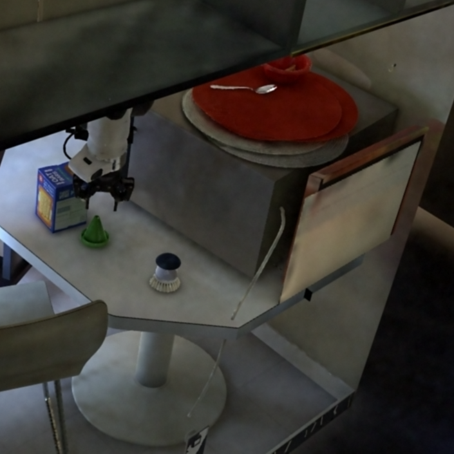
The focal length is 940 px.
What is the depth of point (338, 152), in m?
2.216
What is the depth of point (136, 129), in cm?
219.9
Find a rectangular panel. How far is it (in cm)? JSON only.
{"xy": [329, 221], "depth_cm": 218.4}
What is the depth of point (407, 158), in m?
2.327
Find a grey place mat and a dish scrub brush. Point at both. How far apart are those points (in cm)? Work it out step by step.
Grey place mat: at (338, 148), depth ≈ 223.1 cm
Dish scrub brush: at (165, 264), depth ≈ 214.0 cm
Difference across the image ≈ 48.5 cm
Depth difference = 223.1 − 214.0 = 9.1 cm
Distance = √(difference across the image² + depth difference²) = √(48.5² + 9.1²) = 49.3 cm
